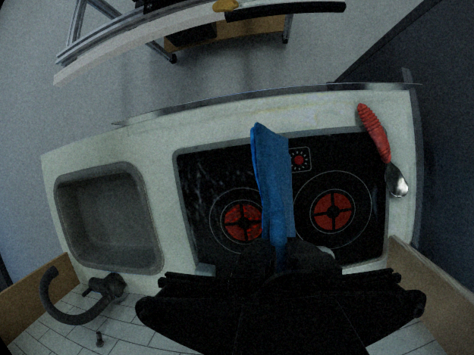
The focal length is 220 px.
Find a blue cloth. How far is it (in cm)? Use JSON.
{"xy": [268, 181], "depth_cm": 12.2}
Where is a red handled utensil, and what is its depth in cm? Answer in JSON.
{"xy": [397, 189], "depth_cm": 25.6}
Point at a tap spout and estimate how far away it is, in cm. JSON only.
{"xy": [80, 321], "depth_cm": 17.2}
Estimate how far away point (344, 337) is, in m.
0.036
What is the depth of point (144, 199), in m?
0.265
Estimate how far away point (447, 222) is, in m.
0.327
